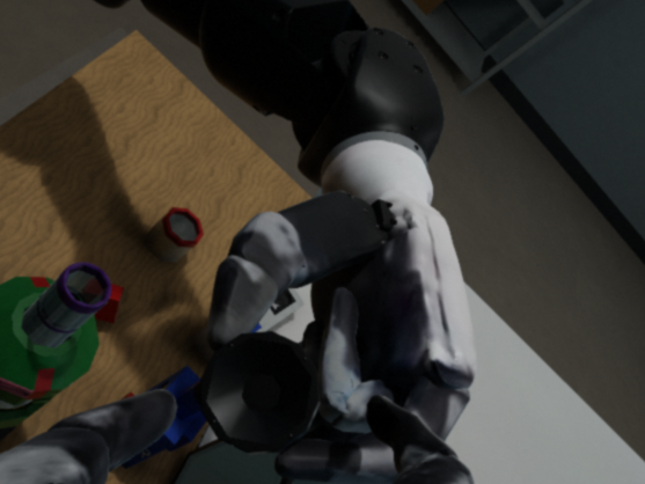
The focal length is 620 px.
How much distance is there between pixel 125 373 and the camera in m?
0.475

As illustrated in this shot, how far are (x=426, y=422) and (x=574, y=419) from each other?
2.760 feet

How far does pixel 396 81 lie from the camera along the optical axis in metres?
0.313

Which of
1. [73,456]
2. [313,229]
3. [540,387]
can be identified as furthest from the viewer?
[540,387]

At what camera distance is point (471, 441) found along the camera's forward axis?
735mm

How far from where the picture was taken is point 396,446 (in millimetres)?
142

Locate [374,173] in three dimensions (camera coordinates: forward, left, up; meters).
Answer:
(0.285, -0.024, 0.032)

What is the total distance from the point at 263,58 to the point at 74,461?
0.840 feet

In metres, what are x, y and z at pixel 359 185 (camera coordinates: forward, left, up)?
(0.287, -0.017, 0.026)

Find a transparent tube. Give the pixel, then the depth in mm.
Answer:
[45,316], 285 mm

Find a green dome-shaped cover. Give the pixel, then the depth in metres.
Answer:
[6, 339], 0.293 metres

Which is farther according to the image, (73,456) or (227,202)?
(227,202)

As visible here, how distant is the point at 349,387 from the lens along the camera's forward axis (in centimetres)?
21.8

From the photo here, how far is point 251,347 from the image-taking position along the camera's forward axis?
7.21 inches

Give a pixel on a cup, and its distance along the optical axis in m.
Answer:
[170, 233], 0.524 m

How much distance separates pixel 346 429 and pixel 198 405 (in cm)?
19.9

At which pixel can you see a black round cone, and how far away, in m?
(244, 402), 0.181 m

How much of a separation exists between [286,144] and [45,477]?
200.7 cm

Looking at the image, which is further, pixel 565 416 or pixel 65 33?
pixel 65 33

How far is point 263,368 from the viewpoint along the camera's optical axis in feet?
0.604

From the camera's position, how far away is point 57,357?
0.304m
